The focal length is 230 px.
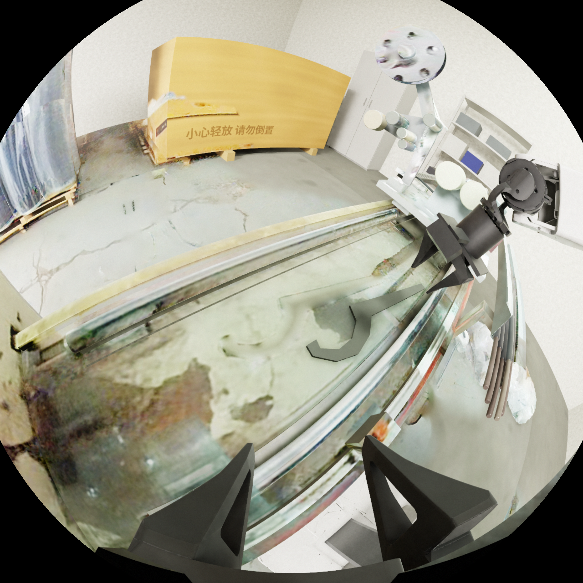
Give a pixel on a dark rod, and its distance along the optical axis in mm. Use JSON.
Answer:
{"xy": [507, 360], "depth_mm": 253}

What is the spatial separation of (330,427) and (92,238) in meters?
1.678

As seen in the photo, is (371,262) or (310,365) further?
(371,262)

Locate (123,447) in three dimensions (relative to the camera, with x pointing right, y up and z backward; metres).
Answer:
(-0.189, -0.175, -0.159)

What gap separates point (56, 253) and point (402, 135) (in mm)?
1906

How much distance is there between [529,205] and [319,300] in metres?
0.332

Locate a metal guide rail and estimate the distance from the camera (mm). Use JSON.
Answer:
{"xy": [302, 432], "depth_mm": 228}

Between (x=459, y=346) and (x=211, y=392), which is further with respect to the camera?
(x=459, y=346)

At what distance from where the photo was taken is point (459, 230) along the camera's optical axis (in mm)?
209

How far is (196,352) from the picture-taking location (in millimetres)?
256

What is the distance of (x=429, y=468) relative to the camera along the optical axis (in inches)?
30.44

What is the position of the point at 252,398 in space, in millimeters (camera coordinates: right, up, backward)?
(-46, -126, -243)

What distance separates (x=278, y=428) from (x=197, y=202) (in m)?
1.654

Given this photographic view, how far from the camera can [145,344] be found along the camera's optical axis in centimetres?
24.1

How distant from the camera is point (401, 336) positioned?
0.302 meters

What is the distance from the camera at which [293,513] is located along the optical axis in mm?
160

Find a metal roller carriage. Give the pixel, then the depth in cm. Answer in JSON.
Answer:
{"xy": [412, 129], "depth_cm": 44.4}

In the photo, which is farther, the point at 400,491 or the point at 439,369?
the point at 439,369

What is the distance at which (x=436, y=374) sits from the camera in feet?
3.764

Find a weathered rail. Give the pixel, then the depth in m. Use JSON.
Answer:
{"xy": [282, 517], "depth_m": 0.155}

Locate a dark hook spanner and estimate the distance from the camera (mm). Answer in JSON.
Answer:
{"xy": [363, 319], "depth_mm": 351}

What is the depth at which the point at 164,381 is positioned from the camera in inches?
8.76
